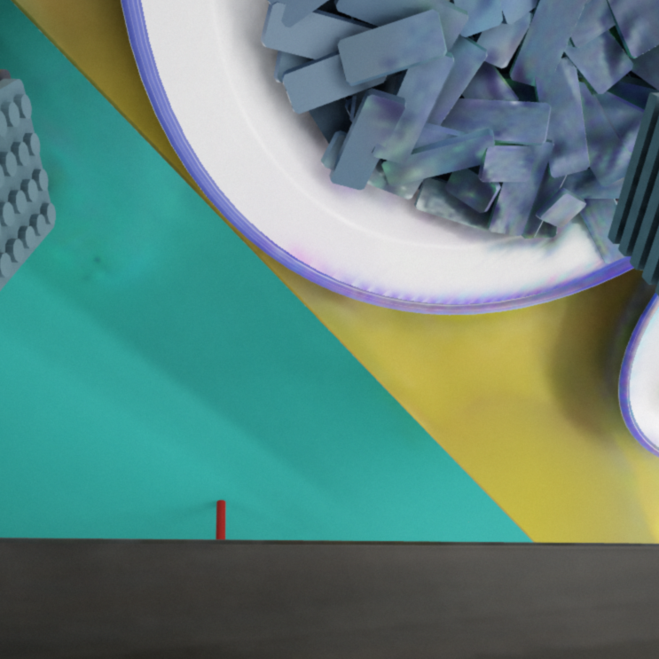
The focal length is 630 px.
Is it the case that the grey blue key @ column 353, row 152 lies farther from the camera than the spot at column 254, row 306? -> no
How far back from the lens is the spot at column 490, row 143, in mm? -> I'd estimate 188 millimeters.
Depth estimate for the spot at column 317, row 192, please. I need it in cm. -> The spot at column 317, row 192 sits about 20.6 centimeters away.
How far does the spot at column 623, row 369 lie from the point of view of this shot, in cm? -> The depth is 27.4 centimeters.
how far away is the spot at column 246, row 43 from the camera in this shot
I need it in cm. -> Looks like 17.7 centimeters.
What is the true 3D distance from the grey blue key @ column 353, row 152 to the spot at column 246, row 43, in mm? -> roughly 42 millimeters
